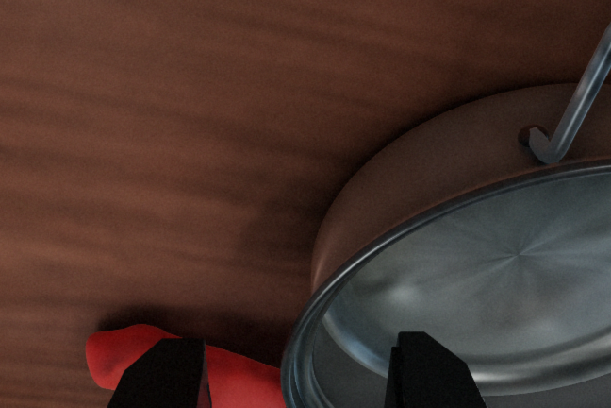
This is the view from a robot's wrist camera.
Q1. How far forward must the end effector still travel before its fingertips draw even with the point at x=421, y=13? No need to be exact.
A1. It's 3 cm.

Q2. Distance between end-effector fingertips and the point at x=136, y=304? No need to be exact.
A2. Something like 5 cm.

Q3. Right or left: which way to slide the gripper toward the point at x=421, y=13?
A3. That's right.

